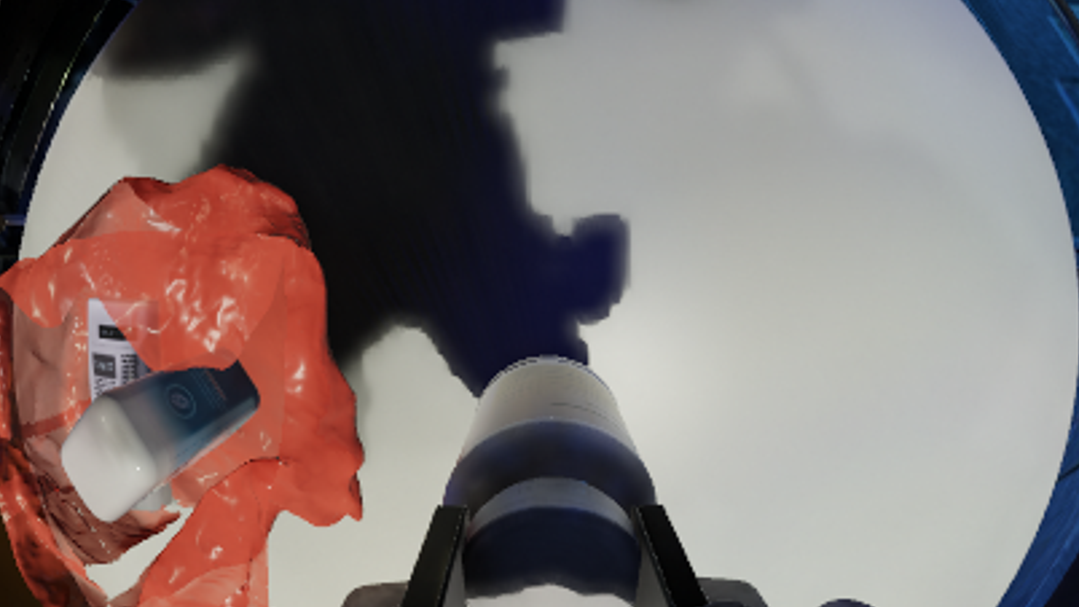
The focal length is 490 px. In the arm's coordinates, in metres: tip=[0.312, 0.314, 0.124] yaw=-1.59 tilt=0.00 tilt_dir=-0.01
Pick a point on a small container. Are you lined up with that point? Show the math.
Small container: pixel (108, 471)
Going straight down, the gripper lands at: (544, 465)
Offset right in the image ≈ -0.160 m
Offset up in the image ≈ -0.007 m
Image right, in the arm's axes = (cos(yaw), sin(yaw)) = (cos(-1.59), sin(-1.59)) = (-0.019, -1.000)
Image up, in the arm's axes = (-sin(yaw), cos(yaw)) = (1.000, -0.019)
Move = offset right · image right + offset up · image up = -0.160 · (-0.019, -1.000) + (-0.007) · (1.000, -0.019) = (-0.004, 0.160) m
Goal = tip + move = (0.312, 0.314) + (-0.004, 0.160) = (0.308, 0.474) m
Length of the move = √((-0.004)² + 0.160²) = 0.160 m
Lined up (within 0.02 m)? 0.160 ≥ 0.02, so no
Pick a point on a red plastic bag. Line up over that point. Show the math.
Red plastic bag: pixel (224, 224)
Going straight down, the gripper lands at: (544, 465)
Offset right in the image ≈ -0.138 m
Offset up in the image ≈ 0.080 m
Image right, in the arm's axes = (cos(yaw), sin(yaw)) = (cos(-1.59), sin(-1.59)) = (-0.019, -1.000)
Image up, in the arm's axes = (-sin(yaw), cos(yaw)) = (1.000, -0.019)
Move = offset right · image right + offset up · image up = -0.138 · (-0.019, -1.000) + 0.080 · (1.000, -0.019) = (0.083, 0.136) m
Goal = tip + move = (0.312, 0.314) + (0.083, 0.136) = (0.395, 0.450) m
Length of the move = √(0.083² + 0.136²) = 0.159 m
Lined up before moving (within 0.02 m)? 0.159 ≥ 0.02, so no
